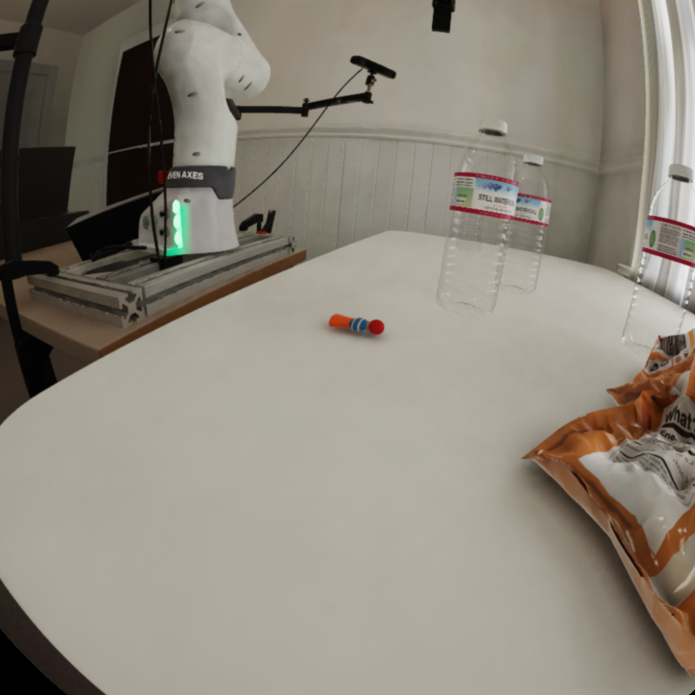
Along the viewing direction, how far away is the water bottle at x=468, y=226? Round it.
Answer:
about 28 cm
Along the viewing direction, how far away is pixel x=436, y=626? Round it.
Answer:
about 7 cm
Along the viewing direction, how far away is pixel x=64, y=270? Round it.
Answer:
about 39 cm
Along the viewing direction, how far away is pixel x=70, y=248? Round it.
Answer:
about 71 cm
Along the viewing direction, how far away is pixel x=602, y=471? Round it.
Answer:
about 10 cm
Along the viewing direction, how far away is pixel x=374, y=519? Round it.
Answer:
about 11 cm
